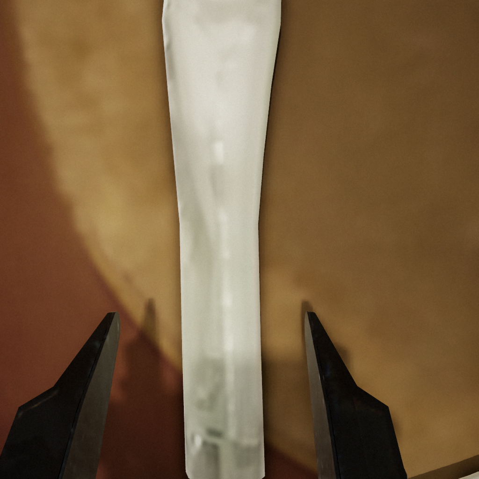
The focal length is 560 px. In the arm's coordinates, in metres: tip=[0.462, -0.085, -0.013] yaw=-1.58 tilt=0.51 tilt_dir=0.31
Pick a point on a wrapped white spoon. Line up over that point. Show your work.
Wrapped white spoon: pixel (207, 142)
Spot straight below the gripper: (230, 293)
Error right in the picture ≈ -0.005 m
Error up in the picture ≈ 0.043 m
Picture right, in the arm's axes = (cos(yaw), sin(yaw)) = (cos(-1.58), sin(-1.58)) = (-0.009, -1.000)
Picture up, in the arm's axes = (-sin(yaw), cos(yaw)) = (1.000, -0.009)
Move = error right × picture right + error up × picture up = -0.005 × (-0.009, -1.000) + 0.043 × (1.000, -0.009) = (0.043, 0.005) m
New position = tip + move = (0.462, -0.085) + (0.043, 0.005) = (0.505, -0.080) m
Distance to move = √(0.043² + 0.005²) = 0.043 m
Lined up before the move (within 0.02 m)? 0.043 ≥ 0.02, so no
